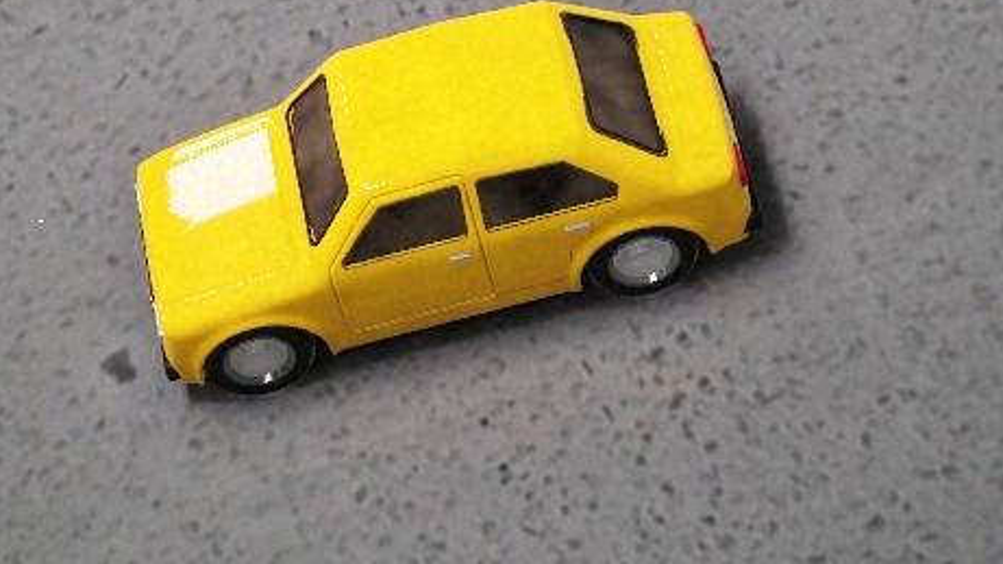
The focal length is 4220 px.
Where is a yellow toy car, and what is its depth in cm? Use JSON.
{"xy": [468, 170], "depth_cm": 70.4}
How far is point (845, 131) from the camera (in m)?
0.745
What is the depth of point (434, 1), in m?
0.787
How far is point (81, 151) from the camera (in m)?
0.779
